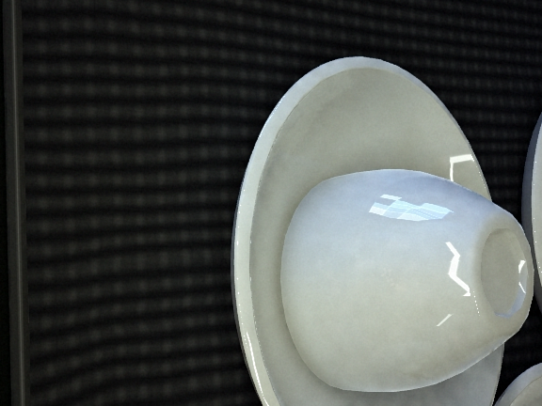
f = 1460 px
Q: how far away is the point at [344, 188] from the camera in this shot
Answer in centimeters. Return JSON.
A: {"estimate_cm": 38.8}
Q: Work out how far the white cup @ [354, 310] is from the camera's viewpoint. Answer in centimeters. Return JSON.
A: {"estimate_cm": 37.1}
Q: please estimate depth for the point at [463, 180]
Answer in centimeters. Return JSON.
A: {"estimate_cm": 43.9}
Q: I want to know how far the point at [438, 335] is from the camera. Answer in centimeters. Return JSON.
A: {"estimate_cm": 36.8}
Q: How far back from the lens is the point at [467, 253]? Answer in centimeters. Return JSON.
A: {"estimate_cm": 36.4}
